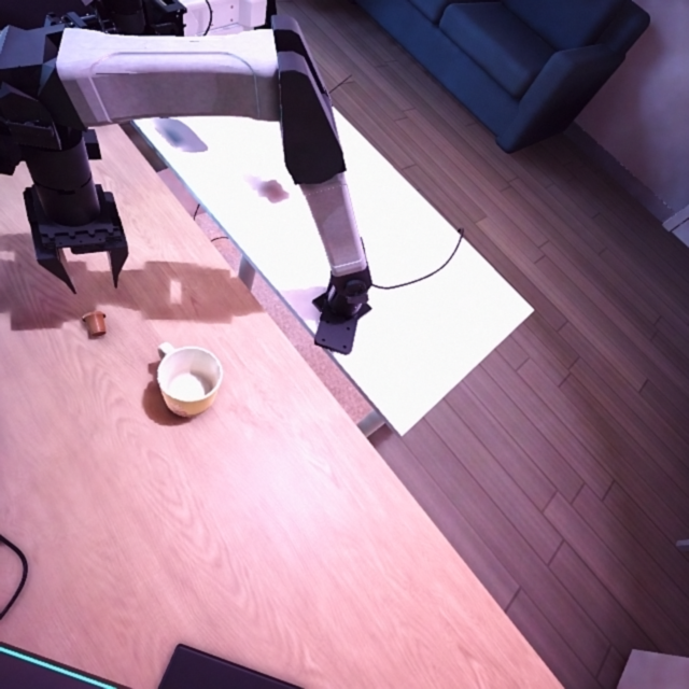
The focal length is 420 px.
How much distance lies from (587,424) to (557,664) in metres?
0.95

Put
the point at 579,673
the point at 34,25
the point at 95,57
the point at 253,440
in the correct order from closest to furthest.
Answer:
1. the point at 95,57
2. the point at 253,440
3. the point at 34,25
4. the point at 579,673

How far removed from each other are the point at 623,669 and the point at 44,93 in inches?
80.91

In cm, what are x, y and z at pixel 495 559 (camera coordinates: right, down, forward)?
(52.3, 74.3, 143.8)

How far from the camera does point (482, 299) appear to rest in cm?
93.8

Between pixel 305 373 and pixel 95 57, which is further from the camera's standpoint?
pixel 305 373

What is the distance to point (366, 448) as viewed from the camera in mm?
679

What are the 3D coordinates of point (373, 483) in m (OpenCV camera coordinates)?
(0.045, 0.219, 0.654)

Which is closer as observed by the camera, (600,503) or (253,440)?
(253,440)

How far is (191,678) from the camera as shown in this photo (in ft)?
1.54

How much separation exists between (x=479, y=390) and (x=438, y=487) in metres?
0.48

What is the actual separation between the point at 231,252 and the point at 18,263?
107.0 cm

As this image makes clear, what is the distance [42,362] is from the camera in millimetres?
584

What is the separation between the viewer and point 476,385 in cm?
177.4

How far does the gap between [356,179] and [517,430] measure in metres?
1.26

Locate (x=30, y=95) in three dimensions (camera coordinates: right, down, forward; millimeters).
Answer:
(-263, -209, 348)

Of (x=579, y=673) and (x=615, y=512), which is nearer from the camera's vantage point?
(x=579, y=673)

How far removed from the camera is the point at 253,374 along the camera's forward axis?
2.221ft

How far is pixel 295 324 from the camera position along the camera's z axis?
1614 mm

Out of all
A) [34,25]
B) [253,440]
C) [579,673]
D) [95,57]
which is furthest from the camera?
[579,673]

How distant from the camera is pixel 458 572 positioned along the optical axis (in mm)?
631

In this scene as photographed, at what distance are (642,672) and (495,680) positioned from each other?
1.17 meters

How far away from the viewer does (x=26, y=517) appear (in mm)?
498
